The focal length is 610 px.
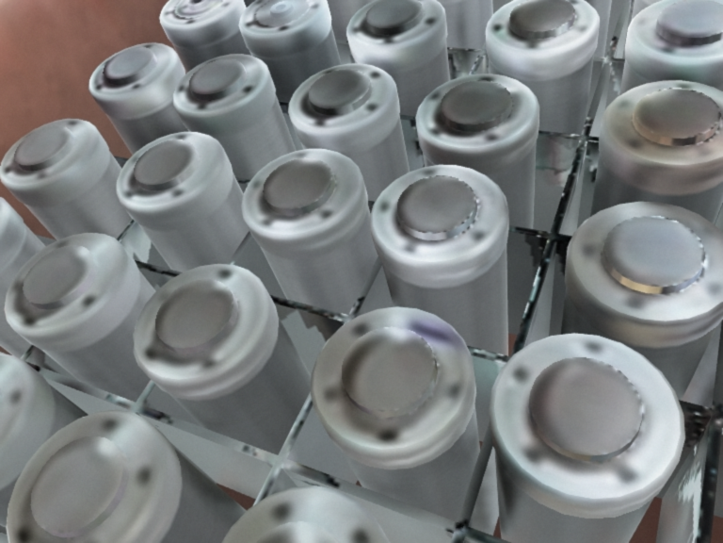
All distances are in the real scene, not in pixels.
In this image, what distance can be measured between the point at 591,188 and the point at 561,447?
4.74 inches

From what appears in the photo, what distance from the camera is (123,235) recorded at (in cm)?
20.3

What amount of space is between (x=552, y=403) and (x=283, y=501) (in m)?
0.052

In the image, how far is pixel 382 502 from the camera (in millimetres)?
133

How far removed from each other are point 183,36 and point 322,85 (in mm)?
81

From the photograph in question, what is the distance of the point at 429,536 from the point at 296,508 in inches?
1.69

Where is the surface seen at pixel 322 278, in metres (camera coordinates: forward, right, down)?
(0.165, -0.011, 0.002)

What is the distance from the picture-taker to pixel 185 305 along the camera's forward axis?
14.1 cm

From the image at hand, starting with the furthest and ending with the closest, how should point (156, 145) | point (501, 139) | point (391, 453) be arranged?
1. point (156, 145)
2. point (501, 139)
3. point (391, 453)

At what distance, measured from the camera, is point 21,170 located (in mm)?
192

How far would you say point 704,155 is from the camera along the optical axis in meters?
0.141

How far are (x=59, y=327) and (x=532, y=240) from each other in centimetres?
12.6

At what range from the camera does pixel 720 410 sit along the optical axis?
0.131 m

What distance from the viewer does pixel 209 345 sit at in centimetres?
13.5

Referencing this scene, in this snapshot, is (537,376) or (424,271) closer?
(537,376)

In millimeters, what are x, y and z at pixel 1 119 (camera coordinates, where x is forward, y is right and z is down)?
(207, -123, -52)

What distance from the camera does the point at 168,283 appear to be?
0.491 ft

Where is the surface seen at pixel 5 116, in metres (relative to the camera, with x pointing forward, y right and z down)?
(0.208, -0.122, -0.053)

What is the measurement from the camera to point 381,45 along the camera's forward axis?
195 millimetres

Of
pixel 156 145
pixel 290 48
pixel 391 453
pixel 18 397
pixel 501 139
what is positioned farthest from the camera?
pixel 290 48

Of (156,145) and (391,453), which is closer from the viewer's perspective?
(391,453)

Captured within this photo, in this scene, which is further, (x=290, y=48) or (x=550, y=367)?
(x=290, y=48)

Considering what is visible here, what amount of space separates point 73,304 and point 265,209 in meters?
0.053
